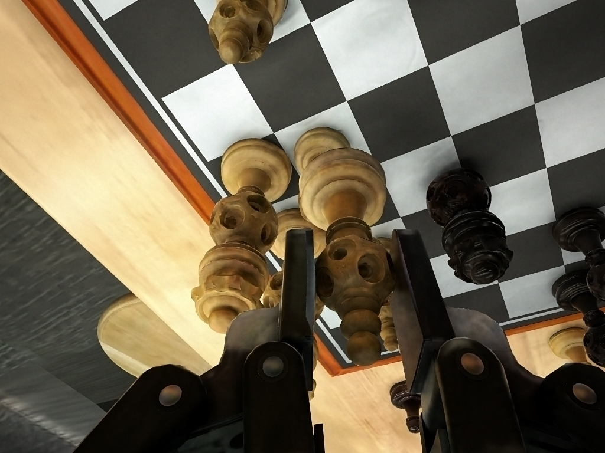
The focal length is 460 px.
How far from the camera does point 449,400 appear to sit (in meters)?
0.081

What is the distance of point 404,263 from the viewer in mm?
111

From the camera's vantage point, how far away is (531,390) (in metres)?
0.088

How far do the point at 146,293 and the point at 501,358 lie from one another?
0.297 meters

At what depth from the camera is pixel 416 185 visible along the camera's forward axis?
247 millimetres

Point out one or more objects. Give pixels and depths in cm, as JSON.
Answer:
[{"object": "tall beige queen", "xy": [231, 259], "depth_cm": 16.9}]

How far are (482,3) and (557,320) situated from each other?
0.230 metres

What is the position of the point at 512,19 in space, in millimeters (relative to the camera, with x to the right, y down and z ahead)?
(87, -86, 191)

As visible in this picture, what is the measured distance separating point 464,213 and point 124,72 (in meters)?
0.168

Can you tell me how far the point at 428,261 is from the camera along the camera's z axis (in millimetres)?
111

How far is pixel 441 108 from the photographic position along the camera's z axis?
0.218 metres

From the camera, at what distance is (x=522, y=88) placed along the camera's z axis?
210 millimetres

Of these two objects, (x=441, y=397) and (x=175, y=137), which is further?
(x=175, y=137)

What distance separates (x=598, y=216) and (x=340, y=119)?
151mm

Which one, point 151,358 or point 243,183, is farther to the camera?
point 151,358

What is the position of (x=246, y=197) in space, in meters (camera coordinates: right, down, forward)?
(-0.024, -0.012, 0.195)

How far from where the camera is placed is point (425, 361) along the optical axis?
9.8cm

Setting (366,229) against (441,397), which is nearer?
(441,397)
